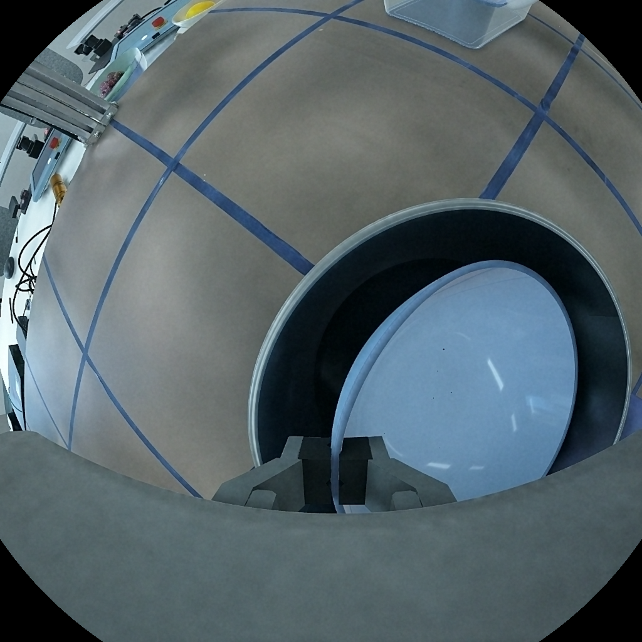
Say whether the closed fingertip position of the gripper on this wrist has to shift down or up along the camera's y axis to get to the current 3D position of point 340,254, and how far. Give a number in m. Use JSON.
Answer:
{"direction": "up", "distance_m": 0.067}

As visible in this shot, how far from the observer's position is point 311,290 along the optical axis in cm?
8.7

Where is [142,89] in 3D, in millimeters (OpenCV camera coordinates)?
(-245, -318, 208)

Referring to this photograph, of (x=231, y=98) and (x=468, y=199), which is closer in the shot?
(x=468, y=199)

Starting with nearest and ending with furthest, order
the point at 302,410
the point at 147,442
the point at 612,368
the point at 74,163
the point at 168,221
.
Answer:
the point at 612,368 → the point at 302,410 → the point at 168,221 → the point at 147,442 → the point at 74,163

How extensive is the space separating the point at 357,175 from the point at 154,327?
0.679 ft

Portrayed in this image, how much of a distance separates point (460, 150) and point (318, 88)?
127mm

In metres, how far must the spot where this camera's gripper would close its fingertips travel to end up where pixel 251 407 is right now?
0.034

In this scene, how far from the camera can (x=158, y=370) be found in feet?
0.682

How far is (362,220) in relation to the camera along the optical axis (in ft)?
0.544

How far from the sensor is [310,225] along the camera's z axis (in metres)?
0.173

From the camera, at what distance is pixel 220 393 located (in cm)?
19.5

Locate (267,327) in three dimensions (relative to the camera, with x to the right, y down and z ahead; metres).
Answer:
(-0.037, 0.005, 0.183)

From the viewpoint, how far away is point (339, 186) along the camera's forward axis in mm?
167

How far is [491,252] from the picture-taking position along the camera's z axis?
0.368 feet

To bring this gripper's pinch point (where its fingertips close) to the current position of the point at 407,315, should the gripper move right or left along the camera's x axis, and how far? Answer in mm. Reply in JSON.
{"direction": "right", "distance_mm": 19}

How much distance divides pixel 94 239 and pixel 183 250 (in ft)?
0.527

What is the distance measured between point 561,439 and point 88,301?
1.424 ft

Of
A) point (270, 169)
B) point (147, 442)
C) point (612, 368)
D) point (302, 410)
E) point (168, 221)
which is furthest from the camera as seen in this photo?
point (147, 442)

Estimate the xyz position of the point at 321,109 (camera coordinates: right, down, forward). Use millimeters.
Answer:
(1, -167, 165)

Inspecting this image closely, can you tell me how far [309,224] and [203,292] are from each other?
96 mm

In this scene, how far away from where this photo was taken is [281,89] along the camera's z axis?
171 mm

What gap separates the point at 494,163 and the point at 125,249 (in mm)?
332

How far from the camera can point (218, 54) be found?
0.182 meters

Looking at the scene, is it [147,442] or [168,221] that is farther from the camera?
[147,442]

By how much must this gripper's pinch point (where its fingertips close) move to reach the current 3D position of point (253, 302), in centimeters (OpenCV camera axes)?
(-5.3, -6.0, 9.7)

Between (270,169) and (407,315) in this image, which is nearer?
(407,315)
